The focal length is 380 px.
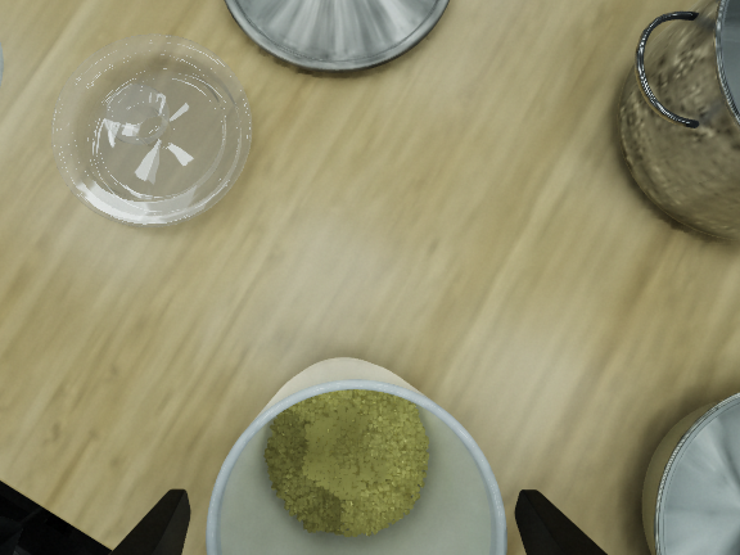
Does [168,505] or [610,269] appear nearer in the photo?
[168,505]

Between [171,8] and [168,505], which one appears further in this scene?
[171,8]

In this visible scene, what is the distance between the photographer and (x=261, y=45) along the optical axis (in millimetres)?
180

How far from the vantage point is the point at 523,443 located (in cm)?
18.2

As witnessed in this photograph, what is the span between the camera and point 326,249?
18.1 cm

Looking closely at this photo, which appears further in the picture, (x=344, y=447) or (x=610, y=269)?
(x=610, y=269)

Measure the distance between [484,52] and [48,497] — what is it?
0.30 metres

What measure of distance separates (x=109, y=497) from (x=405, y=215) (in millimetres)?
190

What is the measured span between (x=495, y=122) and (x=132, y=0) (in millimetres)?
194

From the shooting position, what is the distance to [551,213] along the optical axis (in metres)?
0.19

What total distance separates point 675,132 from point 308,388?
17.8 cm

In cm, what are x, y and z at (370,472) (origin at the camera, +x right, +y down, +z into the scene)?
(0.0, 7.4, 14.5)

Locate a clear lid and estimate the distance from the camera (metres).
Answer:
[125, 125], 0.147 metres

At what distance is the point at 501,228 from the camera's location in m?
0.19

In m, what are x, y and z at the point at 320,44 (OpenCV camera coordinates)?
(-0.025, -0.114, 0.183)

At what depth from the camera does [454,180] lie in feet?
0.62

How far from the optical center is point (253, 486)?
0.12m

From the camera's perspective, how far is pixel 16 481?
15.6 cm
